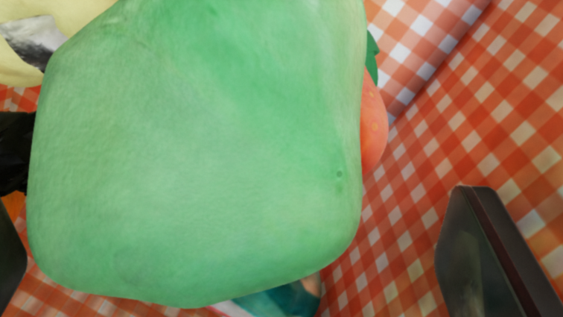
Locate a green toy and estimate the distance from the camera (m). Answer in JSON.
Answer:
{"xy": [199, 201], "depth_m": 0.075}

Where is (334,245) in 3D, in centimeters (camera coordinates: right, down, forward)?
(1.0, 1.7, 8.8)

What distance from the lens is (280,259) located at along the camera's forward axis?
0.270 feet

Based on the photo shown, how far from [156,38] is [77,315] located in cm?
12.0

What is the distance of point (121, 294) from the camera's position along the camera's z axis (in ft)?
0.28

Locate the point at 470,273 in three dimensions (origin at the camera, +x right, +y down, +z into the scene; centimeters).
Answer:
(3.0, 1.8, 7.1)

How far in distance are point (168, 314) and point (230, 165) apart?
0.364 ft

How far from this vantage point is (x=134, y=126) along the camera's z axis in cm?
7.4

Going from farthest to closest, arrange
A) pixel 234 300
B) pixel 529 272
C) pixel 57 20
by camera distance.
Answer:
pixel 234 300
pixel 57 20
pixel 529 272

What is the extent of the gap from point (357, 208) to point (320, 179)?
0.01 metres

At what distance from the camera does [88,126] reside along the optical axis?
0.249 feet

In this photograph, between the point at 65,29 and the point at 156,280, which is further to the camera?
the point at 65,29

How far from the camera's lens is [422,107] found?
0.15 metres

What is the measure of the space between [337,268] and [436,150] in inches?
2.09

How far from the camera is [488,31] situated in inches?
5.16

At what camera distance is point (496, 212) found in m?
0.07

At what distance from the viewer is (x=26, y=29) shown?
107mm

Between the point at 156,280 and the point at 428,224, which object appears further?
the point at 428,224
